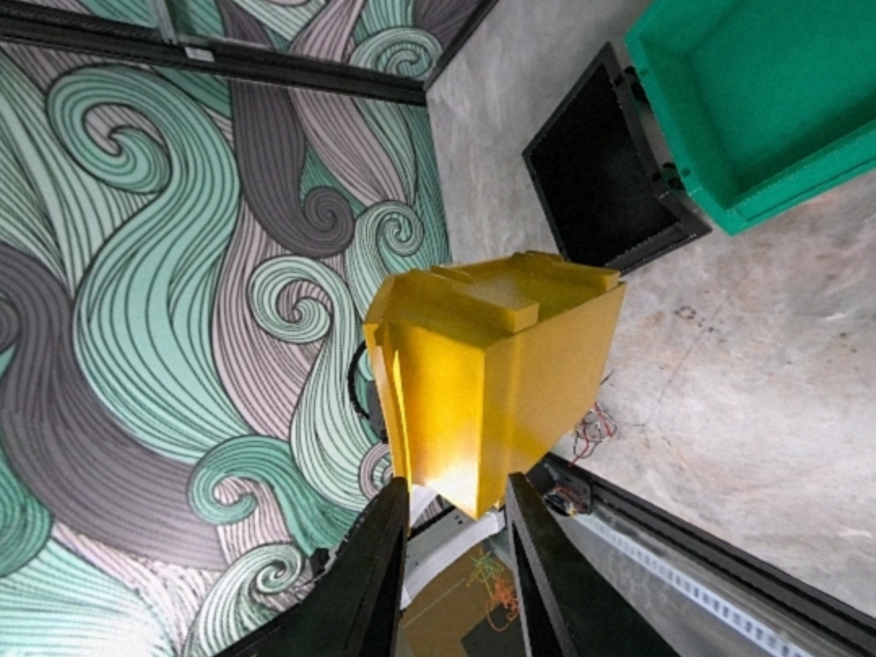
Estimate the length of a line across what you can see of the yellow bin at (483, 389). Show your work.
Real size ≈ 16.6 cm
Edge pixels: (443, 495), (508, 255)
Size in pixels = √((508 − 443)² + (495 − 255)²) = 249 px
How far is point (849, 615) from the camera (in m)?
0.302
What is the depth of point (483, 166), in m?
0.519
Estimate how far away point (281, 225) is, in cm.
55.0
